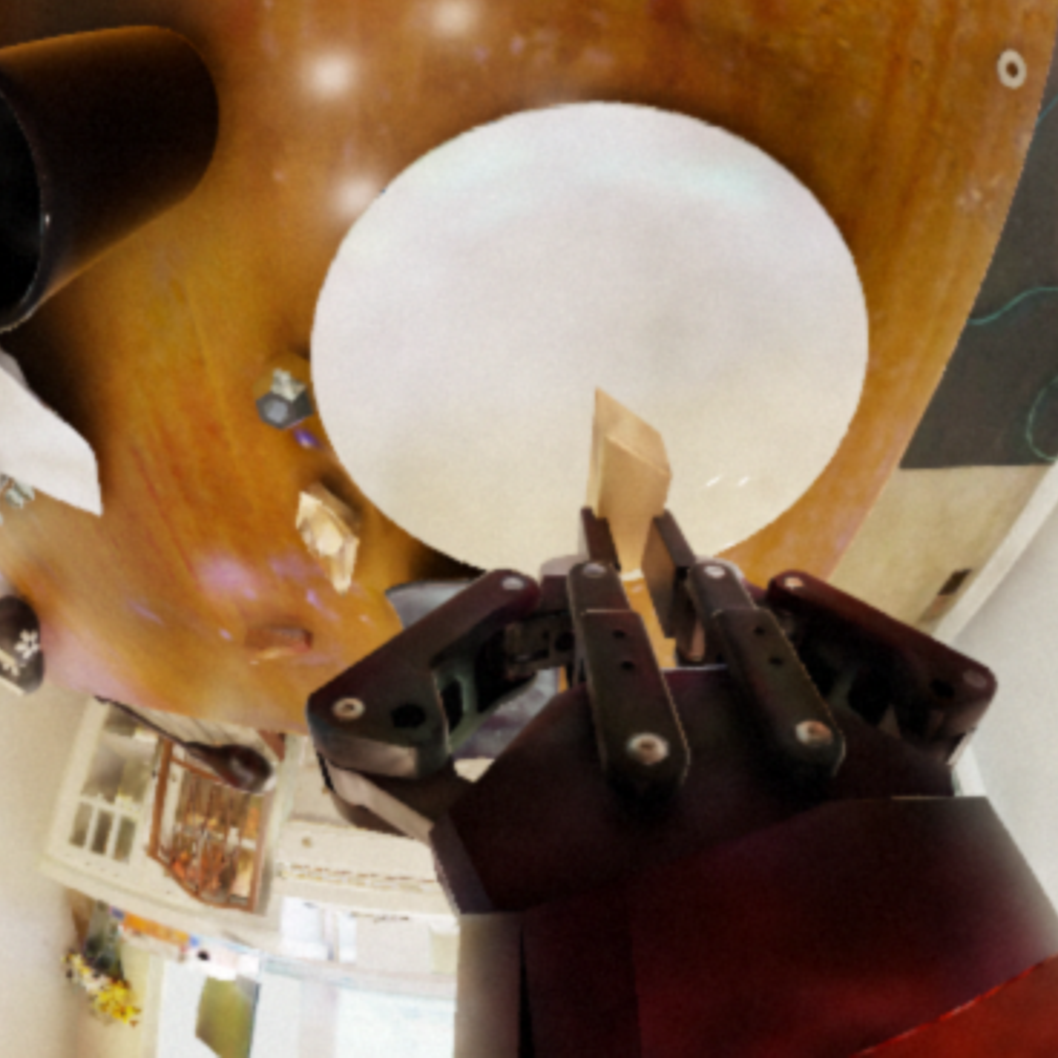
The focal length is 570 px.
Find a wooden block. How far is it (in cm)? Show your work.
Pixel: (622, 478)
Edge pixels: (586, 477), (669, 485)
Apparent size = sqrt((669 - 586)**2 + (485 - 477)**2) = 83 px
True size ~ 2.4 cm
Distance = focal length * true size / apparent size = 570 * 2.4 / 83 = 16.5 cm
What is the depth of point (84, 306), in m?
0.19
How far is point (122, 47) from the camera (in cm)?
9.4
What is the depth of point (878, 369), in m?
0.23
